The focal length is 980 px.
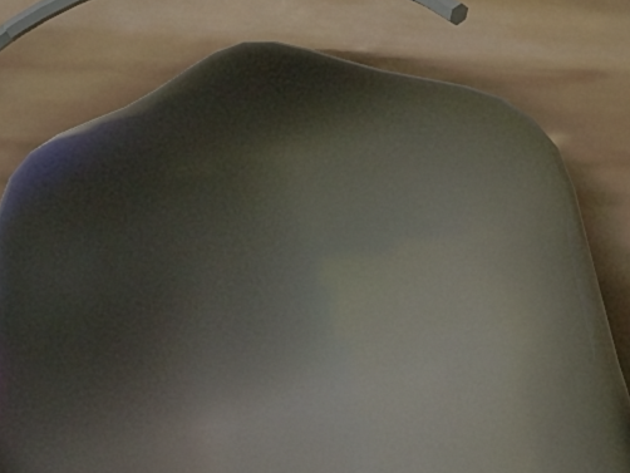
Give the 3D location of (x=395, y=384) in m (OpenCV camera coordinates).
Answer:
(0.009, 0.016, 0.106)

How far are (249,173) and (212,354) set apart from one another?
0.078 ft

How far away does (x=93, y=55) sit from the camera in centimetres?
16.3

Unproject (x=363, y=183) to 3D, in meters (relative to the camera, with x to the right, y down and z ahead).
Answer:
(0.006, -0.006, 0.119)

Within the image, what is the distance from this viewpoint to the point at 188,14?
166 mm

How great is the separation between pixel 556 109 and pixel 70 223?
0.260 feet

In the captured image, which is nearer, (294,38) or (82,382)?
(82,382)

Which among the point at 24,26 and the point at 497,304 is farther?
the point at 24,26

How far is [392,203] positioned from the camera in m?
0.117

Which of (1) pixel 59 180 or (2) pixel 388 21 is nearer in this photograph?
(1) pixel 59 180

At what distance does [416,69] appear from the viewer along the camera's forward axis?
0.160 metres

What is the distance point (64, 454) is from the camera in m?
0.105

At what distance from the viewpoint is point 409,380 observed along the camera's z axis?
0.348ft

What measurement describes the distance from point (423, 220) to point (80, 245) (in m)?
0.041

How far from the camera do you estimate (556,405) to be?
4.18 inches

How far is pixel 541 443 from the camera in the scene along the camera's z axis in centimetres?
10.3

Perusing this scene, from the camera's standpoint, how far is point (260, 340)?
0.358 feet

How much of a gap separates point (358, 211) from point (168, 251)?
2.3cm

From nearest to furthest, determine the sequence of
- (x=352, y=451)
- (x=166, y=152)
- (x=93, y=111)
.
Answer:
(x=352, y=451) → (x=166, y=152) → (x=93, y=111)

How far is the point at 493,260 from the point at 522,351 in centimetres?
1.1

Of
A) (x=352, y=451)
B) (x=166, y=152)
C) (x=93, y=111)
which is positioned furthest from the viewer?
(x=93, y=111)

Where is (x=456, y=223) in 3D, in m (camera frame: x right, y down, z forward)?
(0.016, -0.001, 0.115)
